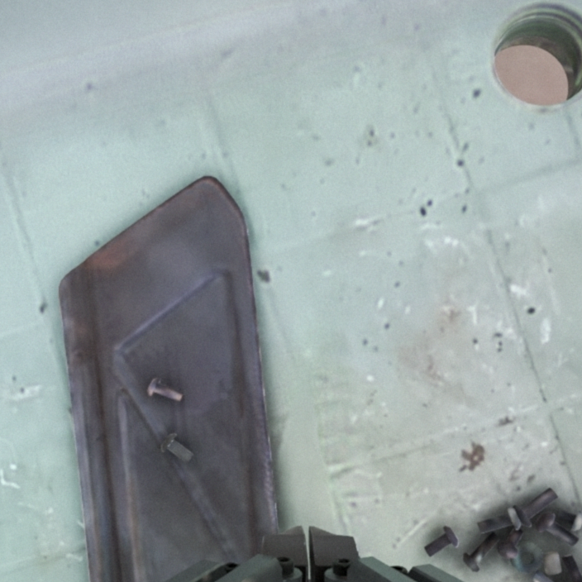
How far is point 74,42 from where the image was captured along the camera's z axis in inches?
11.61

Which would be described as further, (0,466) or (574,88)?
(574,88)

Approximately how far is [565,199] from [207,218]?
15.2cm

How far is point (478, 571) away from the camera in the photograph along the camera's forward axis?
0.25 metres

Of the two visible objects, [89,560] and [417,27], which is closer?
[89,560]

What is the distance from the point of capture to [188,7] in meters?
0.29

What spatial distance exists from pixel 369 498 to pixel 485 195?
0.14 meters

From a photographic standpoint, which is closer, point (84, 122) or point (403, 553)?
point (403, 553)

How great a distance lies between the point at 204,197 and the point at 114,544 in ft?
0.50

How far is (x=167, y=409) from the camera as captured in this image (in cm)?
26.9

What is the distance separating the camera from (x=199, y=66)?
291mm

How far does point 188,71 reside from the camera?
29.1cm

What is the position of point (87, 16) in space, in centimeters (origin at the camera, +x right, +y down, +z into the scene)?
(-9.2, -12.3, 29.6)

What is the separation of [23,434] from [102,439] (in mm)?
36

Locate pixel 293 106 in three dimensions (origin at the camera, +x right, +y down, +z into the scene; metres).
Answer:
(0.001, -0.080, 0.288)

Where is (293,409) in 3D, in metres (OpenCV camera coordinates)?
(0.001, 0.051, 0.270)

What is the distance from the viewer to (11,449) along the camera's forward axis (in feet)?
0.89

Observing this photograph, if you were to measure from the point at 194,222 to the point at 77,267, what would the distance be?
0.06 metres

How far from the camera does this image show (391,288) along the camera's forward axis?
27.5cm

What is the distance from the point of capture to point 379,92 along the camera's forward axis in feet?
0.94

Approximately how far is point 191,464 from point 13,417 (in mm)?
82
